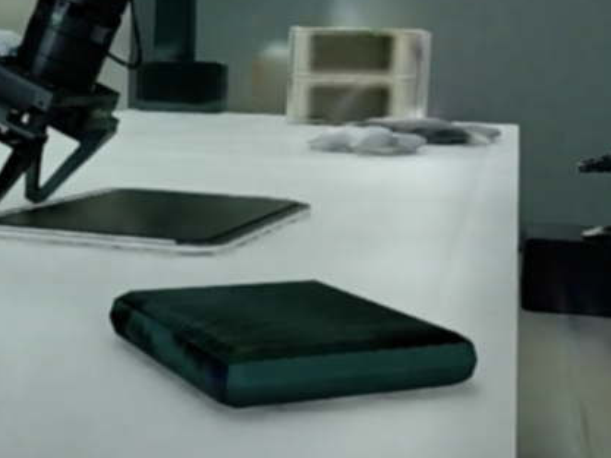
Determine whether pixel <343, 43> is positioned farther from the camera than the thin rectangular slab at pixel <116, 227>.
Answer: Yes.
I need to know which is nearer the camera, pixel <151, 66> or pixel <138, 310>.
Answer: pixel <138, 310>
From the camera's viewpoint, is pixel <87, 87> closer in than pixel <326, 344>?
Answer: No.
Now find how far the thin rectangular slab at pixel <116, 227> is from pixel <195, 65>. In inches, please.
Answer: I'd say 70.0 inches.
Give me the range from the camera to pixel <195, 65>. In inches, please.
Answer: The camera is 94.1 inches from pixel <195, 65>.
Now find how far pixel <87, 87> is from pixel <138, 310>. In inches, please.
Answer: Straight line: 14.5 inches.
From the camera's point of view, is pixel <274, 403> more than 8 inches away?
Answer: Yes.
